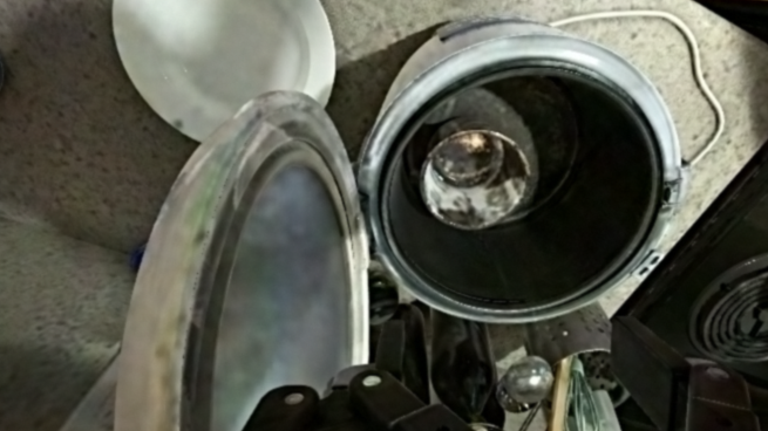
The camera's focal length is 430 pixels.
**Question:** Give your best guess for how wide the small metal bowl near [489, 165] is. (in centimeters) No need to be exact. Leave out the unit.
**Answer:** 11

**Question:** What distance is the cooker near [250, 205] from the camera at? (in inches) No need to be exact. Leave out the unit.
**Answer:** 7

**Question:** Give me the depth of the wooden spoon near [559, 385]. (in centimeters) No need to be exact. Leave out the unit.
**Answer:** 51

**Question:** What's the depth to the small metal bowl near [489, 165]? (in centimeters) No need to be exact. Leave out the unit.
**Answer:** 49

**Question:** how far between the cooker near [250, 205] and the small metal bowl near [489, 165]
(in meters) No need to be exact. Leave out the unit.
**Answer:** 0.35

